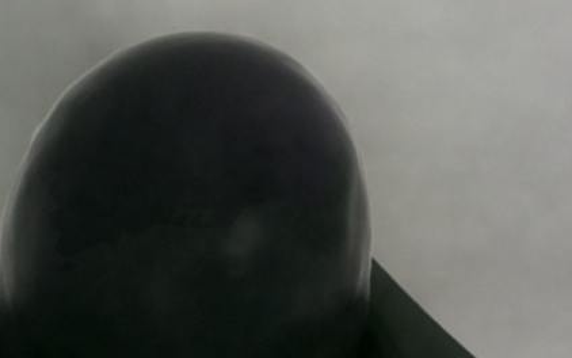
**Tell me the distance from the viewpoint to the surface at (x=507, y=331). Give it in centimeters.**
Its depth is about 20.2cm.

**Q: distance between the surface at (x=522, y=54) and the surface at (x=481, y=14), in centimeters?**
Roughly 1.3cm.

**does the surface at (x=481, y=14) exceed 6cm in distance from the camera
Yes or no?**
Yes.

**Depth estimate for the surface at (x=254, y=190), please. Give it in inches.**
That's 2.6in.

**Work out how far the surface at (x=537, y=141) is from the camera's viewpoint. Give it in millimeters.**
Estimated at 164mm.

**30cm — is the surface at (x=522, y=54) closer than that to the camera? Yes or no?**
Yes.

